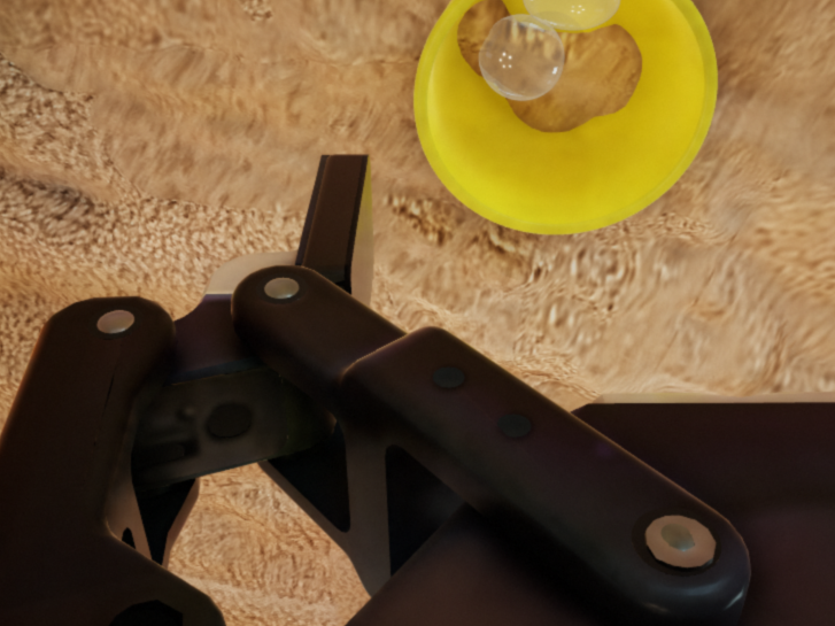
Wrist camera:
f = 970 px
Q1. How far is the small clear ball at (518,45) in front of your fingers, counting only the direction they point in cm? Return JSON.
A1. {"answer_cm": 5.0}

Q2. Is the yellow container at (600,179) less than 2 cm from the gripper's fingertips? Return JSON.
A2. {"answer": false}

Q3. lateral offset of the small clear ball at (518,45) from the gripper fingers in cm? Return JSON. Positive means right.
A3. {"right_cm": -1.4}

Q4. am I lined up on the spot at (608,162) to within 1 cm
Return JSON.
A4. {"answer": false}

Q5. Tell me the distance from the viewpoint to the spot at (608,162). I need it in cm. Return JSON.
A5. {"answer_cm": 21.8}

